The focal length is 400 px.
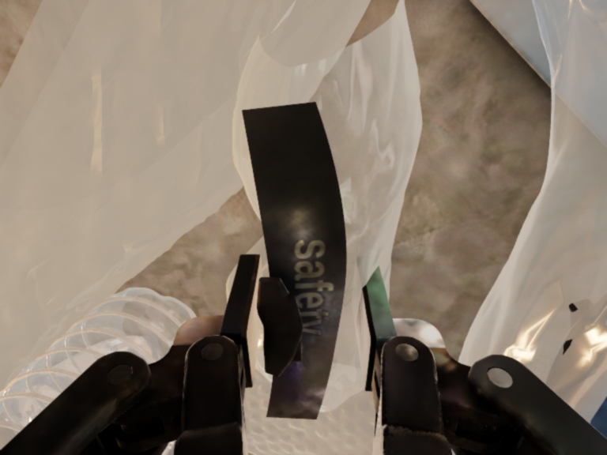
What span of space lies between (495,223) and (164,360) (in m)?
0.11

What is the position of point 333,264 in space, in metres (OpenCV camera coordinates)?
(0.007, 0.009, 0.098)

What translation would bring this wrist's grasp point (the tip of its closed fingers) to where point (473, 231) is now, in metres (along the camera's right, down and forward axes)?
(0.059, -0.016, 0.004)

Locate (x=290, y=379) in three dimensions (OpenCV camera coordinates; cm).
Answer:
(-0.4, 4.7, 12.4)

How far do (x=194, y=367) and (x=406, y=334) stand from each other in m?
0.05

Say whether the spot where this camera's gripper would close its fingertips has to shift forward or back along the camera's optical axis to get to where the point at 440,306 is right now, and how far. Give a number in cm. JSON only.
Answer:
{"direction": "forward", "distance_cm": 2.1}

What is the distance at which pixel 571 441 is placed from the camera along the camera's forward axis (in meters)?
0.07

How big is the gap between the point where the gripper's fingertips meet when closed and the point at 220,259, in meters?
0.05

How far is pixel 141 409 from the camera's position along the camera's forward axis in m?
0.09

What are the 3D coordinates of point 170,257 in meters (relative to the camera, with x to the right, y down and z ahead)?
(-0.059, 0.014, 0.179)

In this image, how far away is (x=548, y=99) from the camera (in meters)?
0.12

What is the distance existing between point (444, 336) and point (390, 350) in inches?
3.24

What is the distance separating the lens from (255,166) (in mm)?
84

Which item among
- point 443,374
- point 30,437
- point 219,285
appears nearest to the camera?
point 30,437

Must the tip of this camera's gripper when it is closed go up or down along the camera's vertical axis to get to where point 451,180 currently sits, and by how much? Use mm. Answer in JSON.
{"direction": "up", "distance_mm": 33}

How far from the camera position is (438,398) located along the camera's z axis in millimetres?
83

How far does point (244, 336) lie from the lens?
101mm

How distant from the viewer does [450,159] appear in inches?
5.22

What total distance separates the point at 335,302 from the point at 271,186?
0.04 meters

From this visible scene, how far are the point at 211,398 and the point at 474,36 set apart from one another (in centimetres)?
11.8

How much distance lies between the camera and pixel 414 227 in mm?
146

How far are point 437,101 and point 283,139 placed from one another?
68mm

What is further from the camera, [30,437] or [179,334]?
[179,334]

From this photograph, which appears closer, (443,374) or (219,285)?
(443,374)

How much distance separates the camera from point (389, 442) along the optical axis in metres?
0.07

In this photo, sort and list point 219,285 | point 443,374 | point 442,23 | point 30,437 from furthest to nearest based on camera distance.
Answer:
point 219,285 → point 442,23 → point 443,374 → point 30,437

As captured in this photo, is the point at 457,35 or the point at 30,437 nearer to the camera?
the point at 30,437
